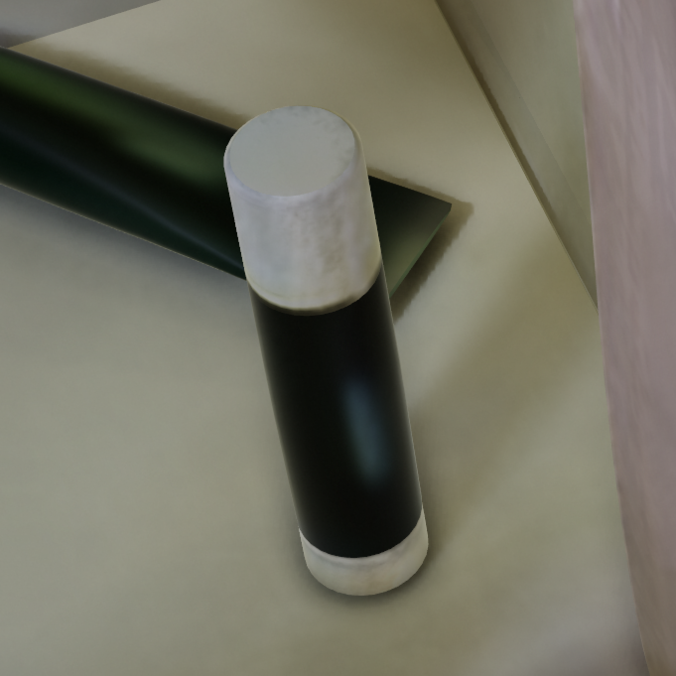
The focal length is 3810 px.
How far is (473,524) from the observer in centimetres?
47.0

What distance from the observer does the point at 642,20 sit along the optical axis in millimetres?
344

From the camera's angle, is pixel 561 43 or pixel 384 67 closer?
pixel 561 43

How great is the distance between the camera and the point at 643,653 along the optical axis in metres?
0.454

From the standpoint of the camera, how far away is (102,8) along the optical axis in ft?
1.768

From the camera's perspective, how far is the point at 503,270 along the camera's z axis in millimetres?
498

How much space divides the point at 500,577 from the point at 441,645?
1.2cm

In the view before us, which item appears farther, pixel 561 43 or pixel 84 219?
pixel 84 219

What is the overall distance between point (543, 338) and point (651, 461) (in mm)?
95

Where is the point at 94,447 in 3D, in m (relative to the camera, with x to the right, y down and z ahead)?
(-0.031, 0.014, 0.486)

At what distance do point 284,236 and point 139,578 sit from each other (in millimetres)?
71

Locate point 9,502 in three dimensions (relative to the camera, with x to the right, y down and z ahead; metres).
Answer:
(-0.042, 0.021, 0.482)

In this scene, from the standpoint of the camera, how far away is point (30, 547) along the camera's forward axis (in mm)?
476

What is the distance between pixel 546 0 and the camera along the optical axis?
1.528ft

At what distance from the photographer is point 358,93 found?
0.524m

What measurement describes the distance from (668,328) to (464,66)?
0.161m
